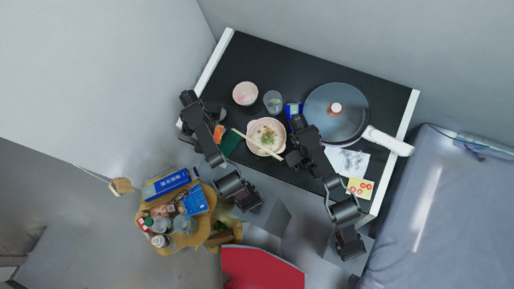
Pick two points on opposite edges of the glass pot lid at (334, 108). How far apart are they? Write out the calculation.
Physical size ≈ 23.8 cm
Opposite edges: (317, 87), (357, 136)
Size in the image = √((357 − 317)² + (136 − 87)²) = 63 px
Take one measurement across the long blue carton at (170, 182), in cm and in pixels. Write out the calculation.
Physical size ≈ 26.4 cm
Opposite edges: (142, 196), (197, 170)
Size in the image = √((197 − 142)² + (196 − 170)²) = 61 px
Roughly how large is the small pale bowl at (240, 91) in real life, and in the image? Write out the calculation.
Physical size ≈ 10.2 cm
Opposite edges: (234, 87), (256, 98)
Size in the image = √((256 − 234)² + (98 − 87)²) = 25 px
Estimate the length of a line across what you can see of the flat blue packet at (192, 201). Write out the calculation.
Physical size ≈ 12.3 cm
Opposite edges: (188, 190), (198, 216)
Size in the image = √((198 − 188)² + (216 − 190)²) = 28 px
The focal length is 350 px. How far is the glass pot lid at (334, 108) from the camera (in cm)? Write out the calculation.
Depth = focal length × physical size / size in the image = 350 × 23.8 / 63 = 132.2 cm
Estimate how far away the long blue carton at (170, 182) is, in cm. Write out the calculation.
Depth = focal length × physical size / size in the image = 350 × 26.4 / 61 = 151.5 cm
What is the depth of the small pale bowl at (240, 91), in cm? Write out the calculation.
Depth = focal length × physical size / size in the image = 350 × 10.2 / 25 = 142.8 cm
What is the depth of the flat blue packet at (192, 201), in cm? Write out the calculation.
Depth = focal length × physical size / size in the image = 350 × 12.3 / 28 = 153.8 cm
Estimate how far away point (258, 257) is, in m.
1.599
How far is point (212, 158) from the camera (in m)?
0.971
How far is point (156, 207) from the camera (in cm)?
155.5
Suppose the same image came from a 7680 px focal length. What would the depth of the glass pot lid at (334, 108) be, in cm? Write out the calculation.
Depth = focal length × physical size / size in the image = 7680 × 23.8 / 63 = 2901.3 cm
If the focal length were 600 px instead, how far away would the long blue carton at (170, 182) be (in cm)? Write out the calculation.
Depth = focal length × physical size / size in the image = 600 × 26.4 / 61 = 259.7 cm
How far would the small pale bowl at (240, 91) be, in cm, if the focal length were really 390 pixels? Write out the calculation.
Depth = focal length × physical size / size in the image = 390 × 10.2 / 25 = 159.1 cm
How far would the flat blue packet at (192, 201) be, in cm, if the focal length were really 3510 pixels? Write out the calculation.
Depth = focal length × physical size / size in the image = 3510 × 12.3 / 28 = 1541.9 cm
